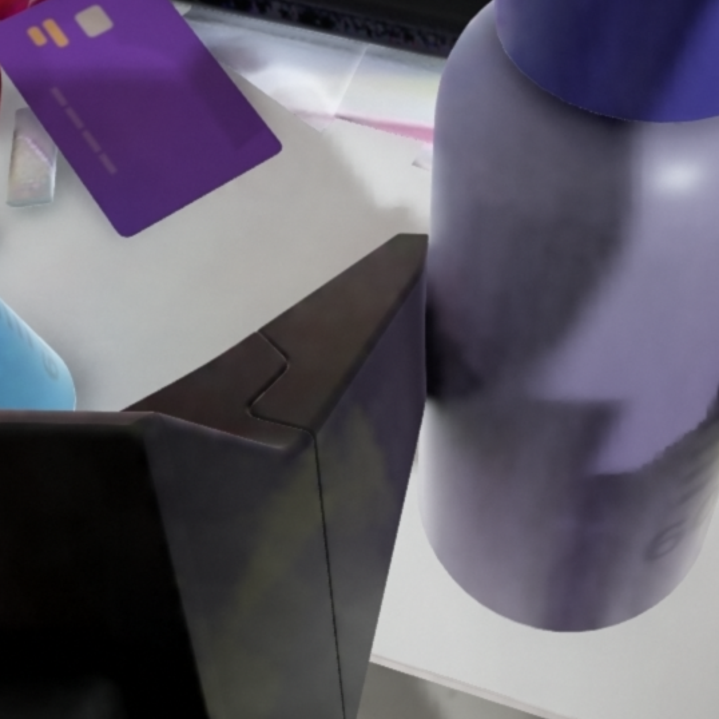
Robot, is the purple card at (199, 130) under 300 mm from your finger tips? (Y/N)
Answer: Y
